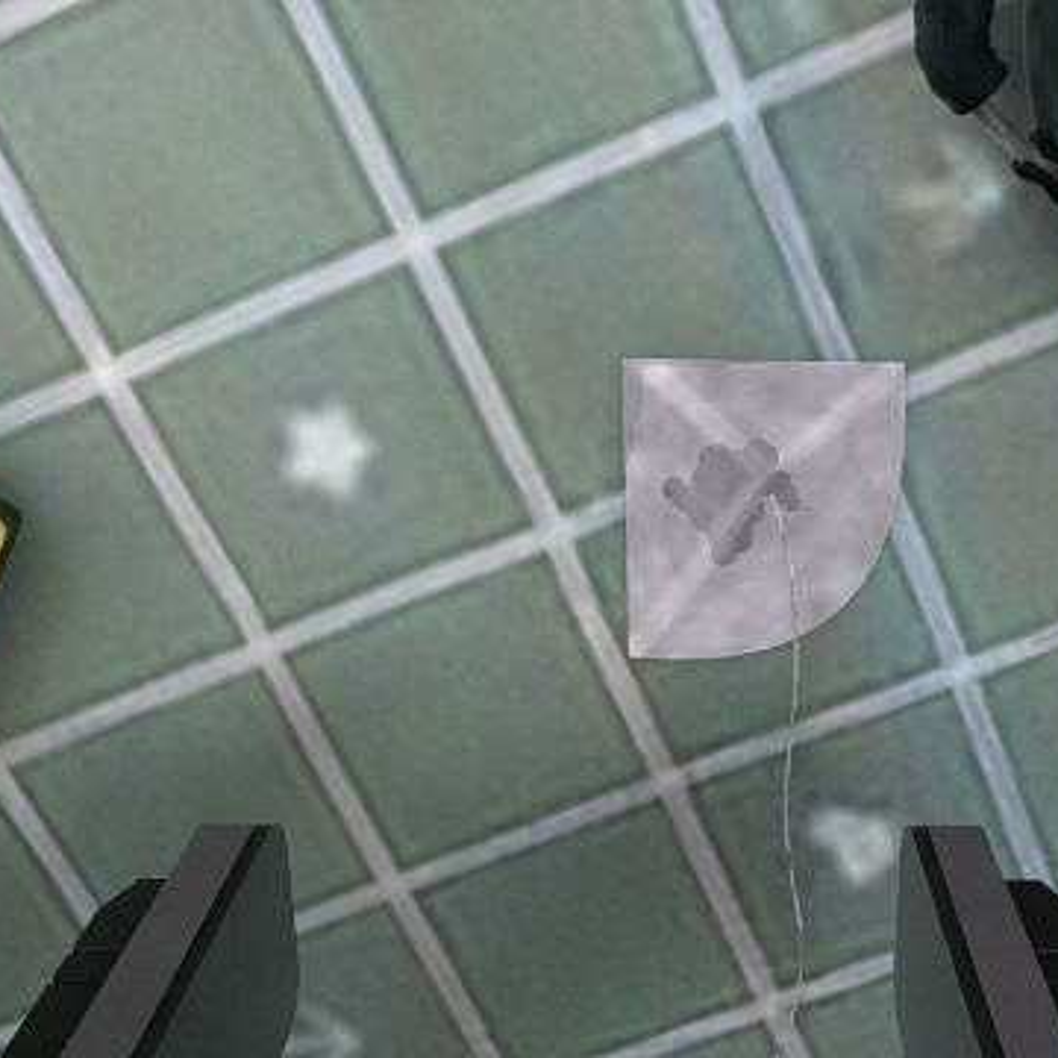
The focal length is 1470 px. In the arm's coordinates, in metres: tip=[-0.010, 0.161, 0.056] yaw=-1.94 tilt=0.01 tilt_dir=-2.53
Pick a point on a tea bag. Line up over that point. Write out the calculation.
Tea bag: pixel (697, 556)
Going straight down, the gripper lands at: (622, 569)
Offset right in the image ≈ 0.011 m
Offset up in the image ≈ 0.007 m
Image right, in the arm's axes = (cos(yaw), sin(yaw)) = (cos(-1.94), sin(-1.94)) = (-0.361, -0.933)
Image up, in the arm's axes = (-sin(yaw), cos(yaw)) = (0.933, -0.361)
Move = offset right * image right + offset up * image up = 0.011 * (-0.361, -0.933) + 0.007 * (0.933, -0.361) = (0.003, -0.013) m
Target = tip + move = (-0.010, 0.161) + (0.003, -0.013) = (-0.007, 0.148) m
Length of the move = sqrt(0.003^2 + (-0.013)^2) = 0.013 m
Lined up before the move (within 0.02 m)? 0.013 < 0.02, so yes
